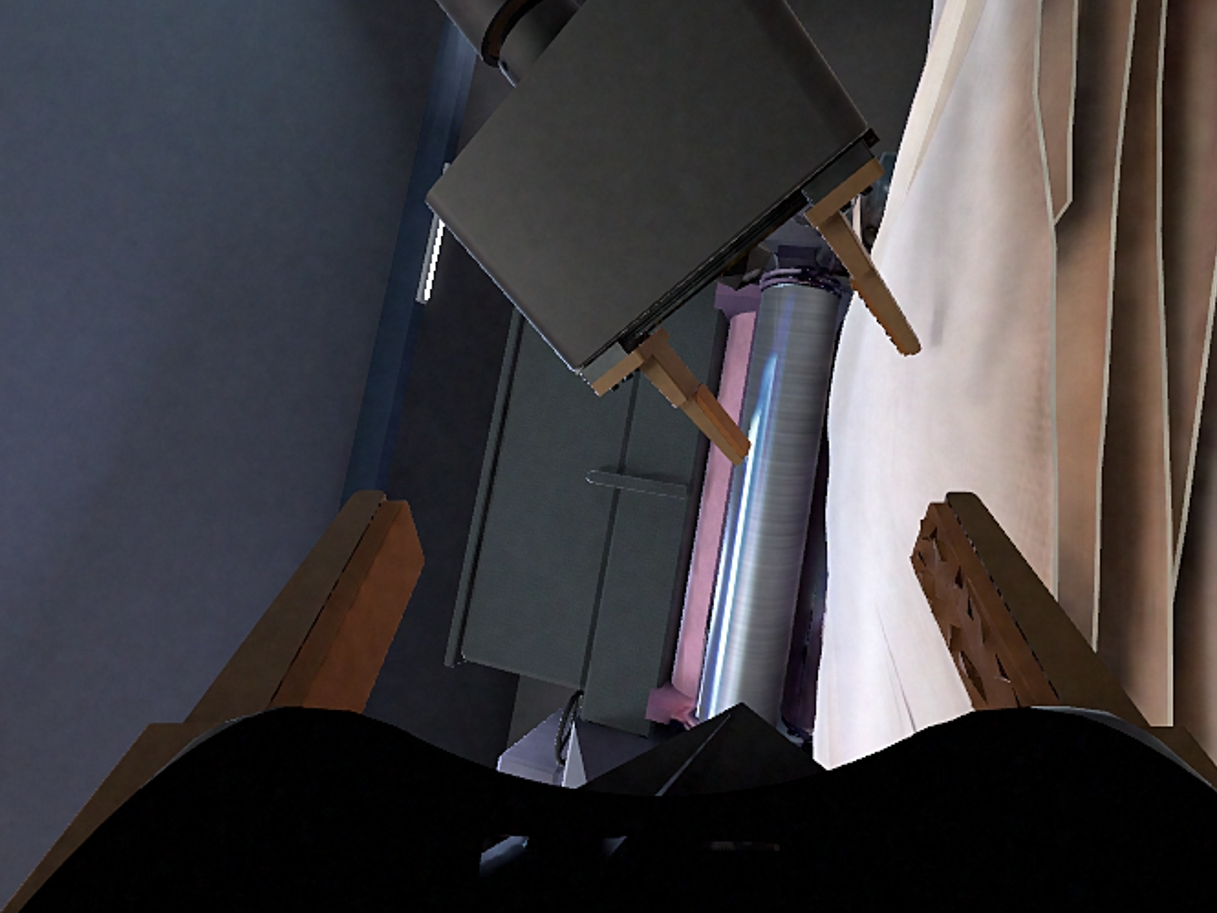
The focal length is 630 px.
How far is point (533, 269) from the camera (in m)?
0.240
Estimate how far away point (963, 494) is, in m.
0.085
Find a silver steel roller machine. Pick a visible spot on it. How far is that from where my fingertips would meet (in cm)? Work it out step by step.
Where the fingertips would meet: at (664, 531), depth: about 8.9 cm
Silver steel roller machine: at (765, 588), depth: about 147.4 cm
Forward = object depth - fingertip depth = 147.4 - 8.9 = 138.5 cm
Right of the fingertips: about 24.1 cm
Down from the fingertips: about 36.4 cm
Total distance = sqrt(forward^2 + right^2 + down^2) = sqrt(138.5^2 + 24.1^2 + 36.4^2) = 145.2 cm
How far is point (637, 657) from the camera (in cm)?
172.5
